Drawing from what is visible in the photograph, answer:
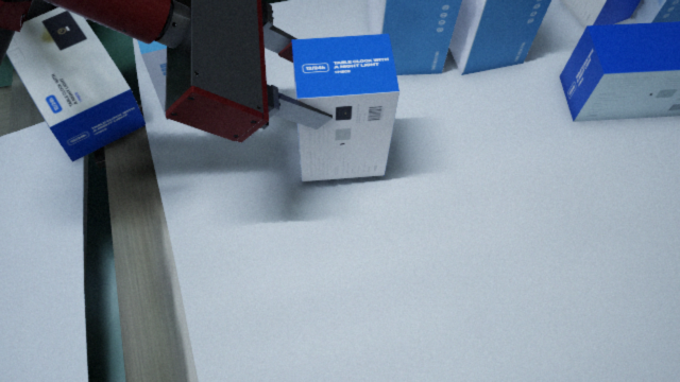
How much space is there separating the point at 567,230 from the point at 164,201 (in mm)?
464

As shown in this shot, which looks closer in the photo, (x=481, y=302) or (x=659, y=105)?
(x=481, y=302)

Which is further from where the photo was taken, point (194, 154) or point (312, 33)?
point (312, 33)

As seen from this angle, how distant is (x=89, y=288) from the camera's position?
76.5 centimetres

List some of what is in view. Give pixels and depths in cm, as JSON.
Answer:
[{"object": "box", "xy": [623, 56], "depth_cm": 70.9}]

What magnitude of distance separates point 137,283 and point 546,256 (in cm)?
45.2

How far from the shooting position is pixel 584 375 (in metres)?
0.636

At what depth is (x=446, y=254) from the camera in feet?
2.277

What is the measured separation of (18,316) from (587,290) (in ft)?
1.993

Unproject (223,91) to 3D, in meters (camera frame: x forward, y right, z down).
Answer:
(0.498, -0.093, -0.080)

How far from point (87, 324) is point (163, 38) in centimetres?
40.1

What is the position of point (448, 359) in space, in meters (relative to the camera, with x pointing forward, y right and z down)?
(0.640, 0.112, 0.173)

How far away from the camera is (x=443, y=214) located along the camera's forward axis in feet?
2.351

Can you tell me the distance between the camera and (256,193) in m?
0.722

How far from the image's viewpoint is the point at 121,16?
0.477 meters

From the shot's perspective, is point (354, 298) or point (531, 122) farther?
point (531, 122)

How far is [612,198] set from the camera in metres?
0.733

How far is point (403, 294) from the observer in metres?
0.671
